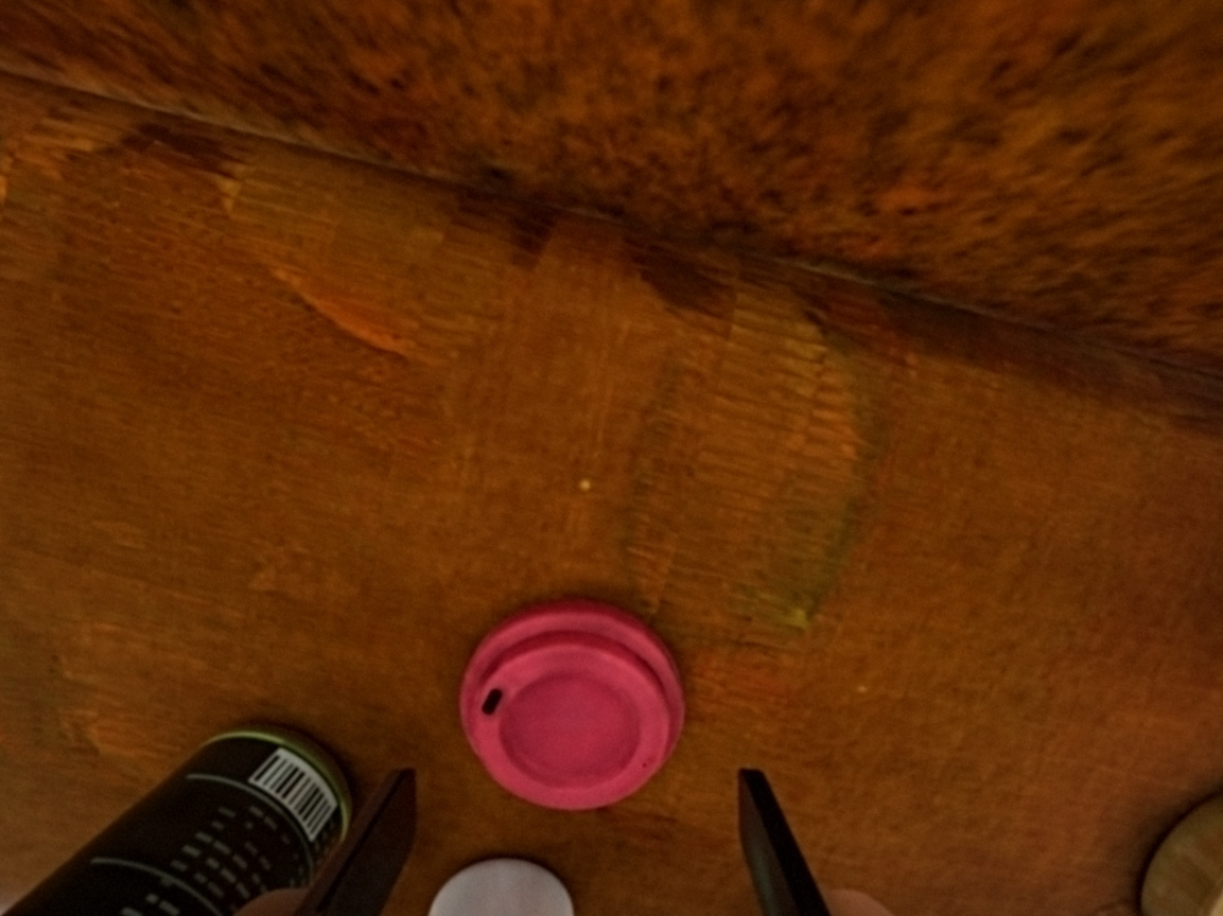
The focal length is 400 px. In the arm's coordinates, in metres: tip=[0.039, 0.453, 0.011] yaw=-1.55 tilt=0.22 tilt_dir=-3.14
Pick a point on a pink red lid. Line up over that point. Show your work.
Pink red lid: pixel (577, 711)
Spot straight below the gripper: (585, 674)
Gap right in the image ≈ -0.004 m
Gap up in the image ≈ -0.023 m
Image right, in the arm's axes = (cos(yaw), sin(yaw)) = (cos(-1.55), sin(-1.55)) = (0.021, -1.000)
Image up, in the arm's axes = (-sin(yaw), cos(yaw)) = (1.000, 0.021)
Move = gap right × image right + gap up × image up = -0.004 × (0.021, -1.000) + (-0.023) × (1.000, 0.021) = (-0.023, 0.004) m
Target = tip + move = (0.039, 0.453) + (-0.023, 0.004) = (0.016, 0.457) m
Distance to move = √((-0.023)² + 0.004²) = 0.023 m
Lined up to begin with (within 0.02 m)? 0.023 ≥ 0.02, so no
